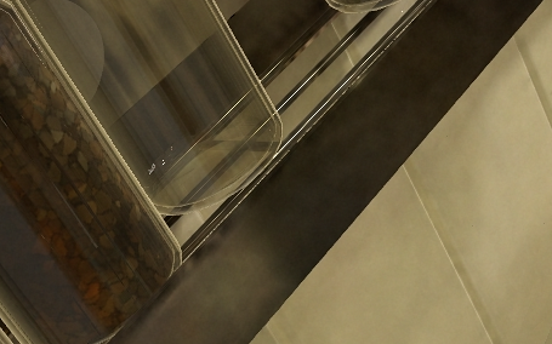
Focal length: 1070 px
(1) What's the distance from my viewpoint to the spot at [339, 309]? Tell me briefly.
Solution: Roughly 37.0 cm from the viewpoint.
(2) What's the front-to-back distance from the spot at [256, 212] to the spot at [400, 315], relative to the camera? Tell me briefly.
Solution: 16.3 cm farther.
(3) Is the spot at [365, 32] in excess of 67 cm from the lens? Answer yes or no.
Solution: No.
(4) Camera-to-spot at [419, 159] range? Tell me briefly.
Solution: Approximately 39.6 cm.
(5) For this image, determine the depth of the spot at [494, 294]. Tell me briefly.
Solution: About 42.9 cm from the camera.
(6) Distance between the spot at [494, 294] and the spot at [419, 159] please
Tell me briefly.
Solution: 7.2 cm or so.
